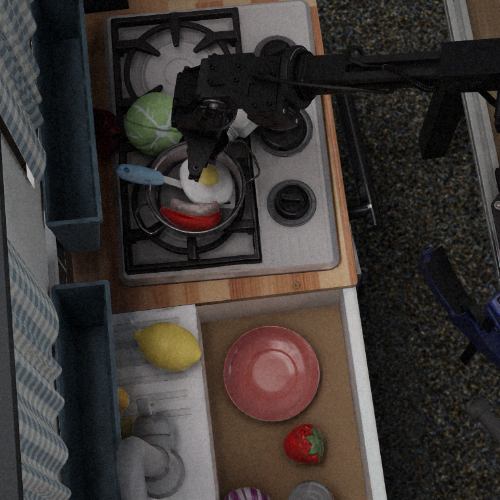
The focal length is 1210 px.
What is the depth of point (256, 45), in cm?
125.3
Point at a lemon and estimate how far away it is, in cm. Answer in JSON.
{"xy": [166, 338], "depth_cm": 113.2}
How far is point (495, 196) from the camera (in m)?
1.19
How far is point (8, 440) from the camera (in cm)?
62.8
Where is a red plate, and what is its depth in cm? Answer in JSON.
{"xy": [273, 370], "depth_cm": 124.7}
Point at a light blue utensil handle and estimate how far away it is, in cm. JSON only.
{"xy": [137, 177], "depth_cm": 114.0}
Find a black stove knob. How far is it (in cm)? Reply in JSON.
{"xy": [297, 204], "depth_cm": 118.7}
